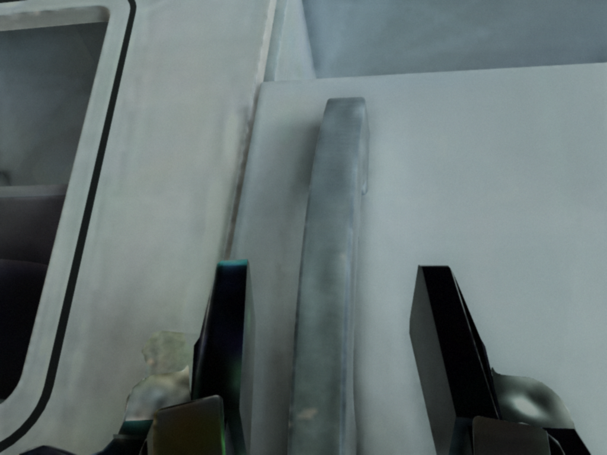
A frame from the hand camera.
Now find how far the spot at x=129, y=59 is from the spot at x=262, y=41. [centimeters]
Close to 5.5 cm.
the depth at the spot at x=357, y=111 (centimeters)?
The depth is 18.6 cm.
Please tell me the depth of the spot at x=129, y=59 as seen from the camera. [centimeters]
25.2 cm, roughly.
If I'm looking through this camera, how far away is the spot at x=272, y=142 (centimeters)?
I'd say 21.4 cm.
I'm trying to tell which is farther from the camera, the spot at x=284, y=39 or the spot at x=549, y=50.
The farther one is the spot at x=549, y=50.
Is the spot at x=262, y=41 nearer the camera than the spot at x=94, y=242 is? (yes/no)
no
I want to know how far the spot at x=284, y=39 is from the spot at x=357, y=111. [centimeters]
About 10.1 cm.
